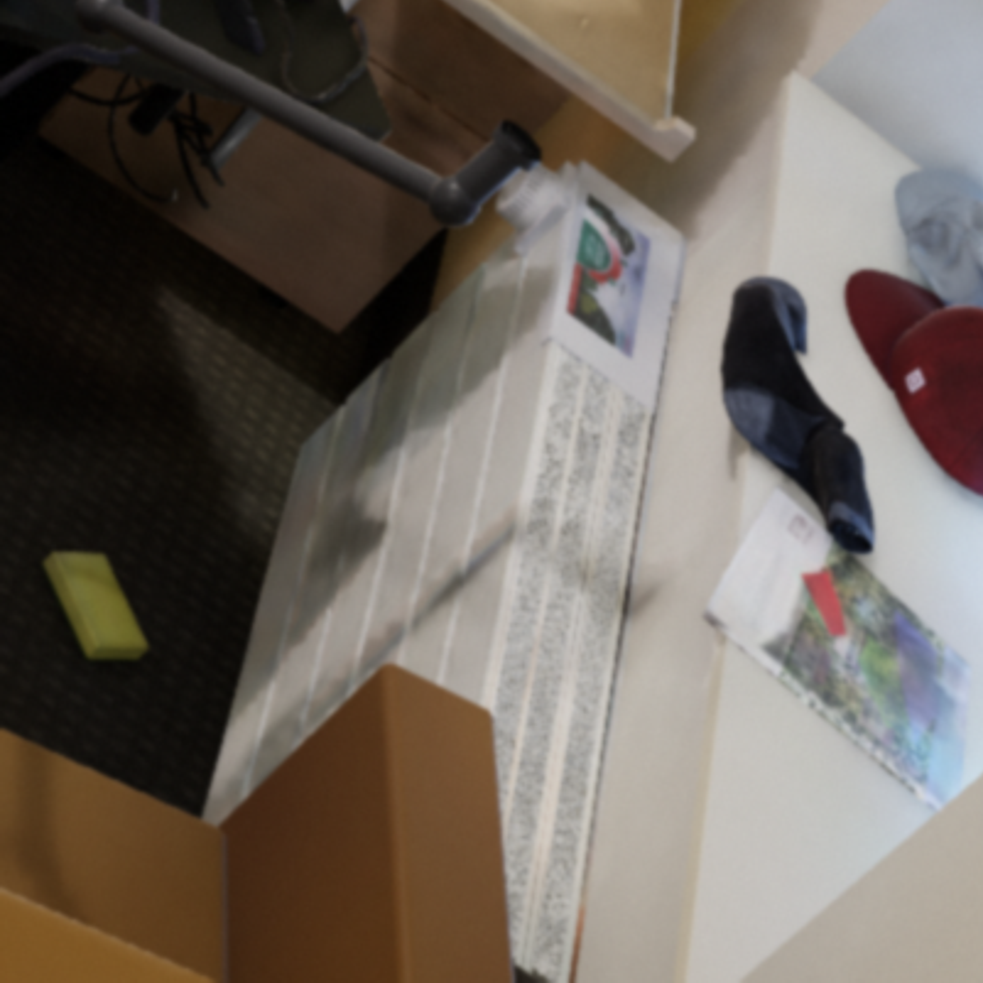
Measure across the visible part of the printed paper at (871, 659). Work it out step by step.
Real span ≈ 24.7 cm
Opposite edges: (738, 549), (965, 738)
Span in pixels = sqrt((965 - 738)^2 + (738 - 549)^2) = 295 px
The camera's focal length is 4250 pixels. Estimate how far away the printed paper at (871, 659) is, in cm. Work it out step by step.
Depth = focal length * real span / span in pixels = 4250 * 24.7 / 295 = 355.8 cm
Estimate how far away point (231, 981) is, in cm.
309.3
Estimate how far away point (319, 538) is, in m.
3.96
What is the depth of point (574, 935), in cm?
322.5
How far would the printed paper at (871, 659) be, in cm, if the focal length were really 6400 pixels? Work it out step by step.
Depth = focal length * real span / span in pixels = 6400 * 24.7 / 295 = 535.9 cm
